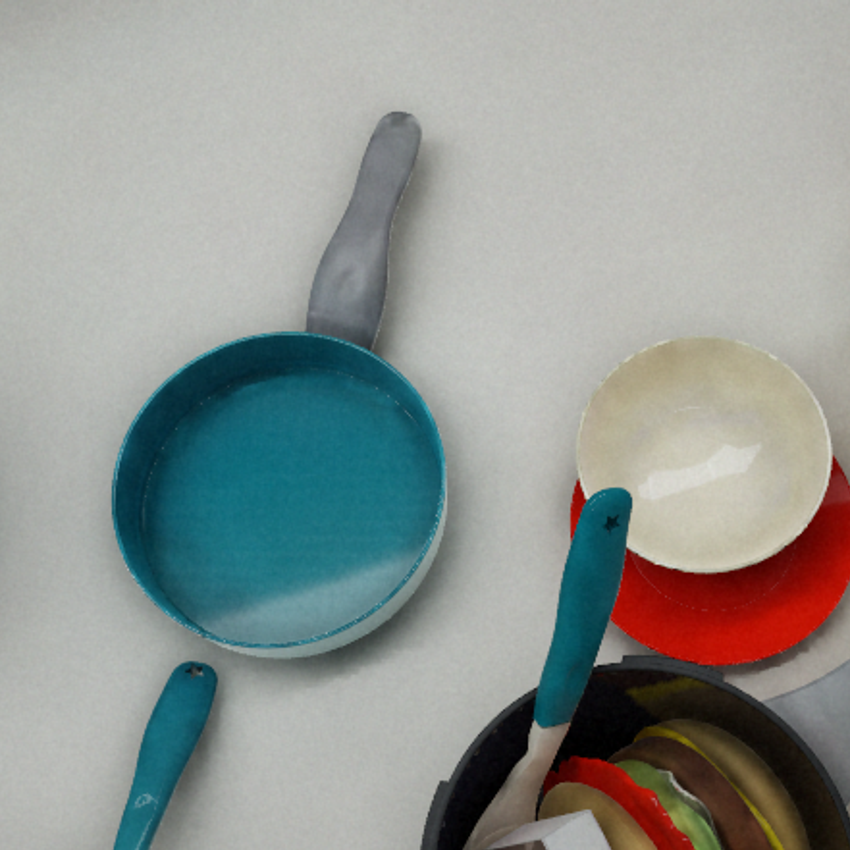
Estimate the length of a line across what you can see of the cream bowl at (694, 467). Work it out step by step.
Actual span ≈ 8.2 cm
Edges: (576, 453), (832, 453)
Span in pixels = 832 − 576 = 256 px
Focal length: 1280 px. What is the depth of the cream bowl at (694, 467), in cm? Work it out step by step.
Depth = focal length × actual span ÷ span in pixels = 1280 × 8.2 ÷ 256 = 41.0 cm
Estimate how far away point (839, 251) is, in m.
0.481
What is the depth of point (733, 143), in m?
0.498
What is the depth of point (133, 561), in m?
0.431
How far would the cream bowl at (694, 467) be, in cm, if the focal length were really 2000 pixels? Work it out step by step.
Depth = focal length × actual span ÷ span in pixels = 2000 × 8.2 ÷ 256 = 64.1 cm
